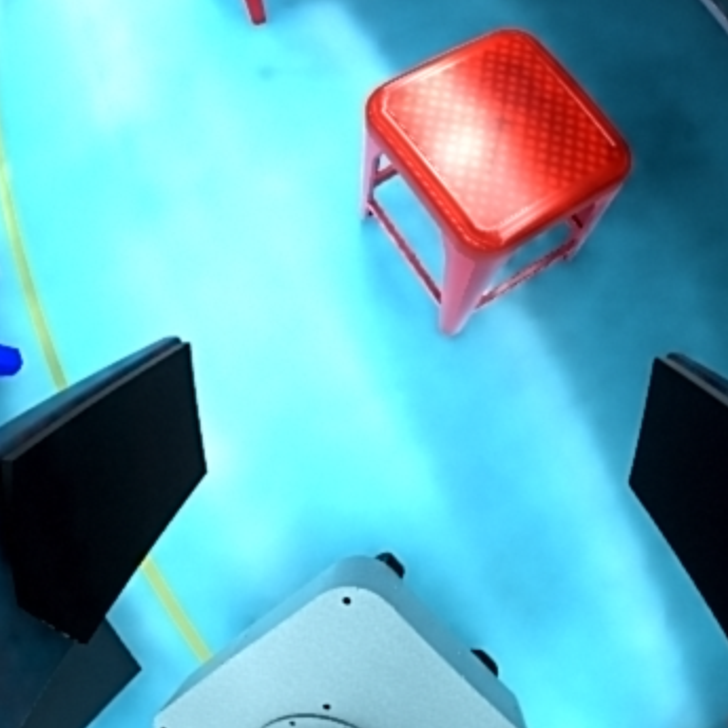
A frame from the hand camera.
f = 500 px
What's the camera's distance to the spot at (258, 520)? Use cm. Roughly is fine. 102 cm
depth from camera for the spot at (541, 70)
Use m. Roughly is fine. 0.56 m
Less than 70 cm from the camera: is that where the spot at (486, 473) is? No
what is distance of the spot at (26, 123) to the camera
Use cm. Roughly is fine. 116 cm
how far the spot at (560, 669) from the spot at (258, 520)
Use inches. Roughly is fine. 31 in
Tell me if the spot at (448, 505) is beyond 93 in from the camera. No
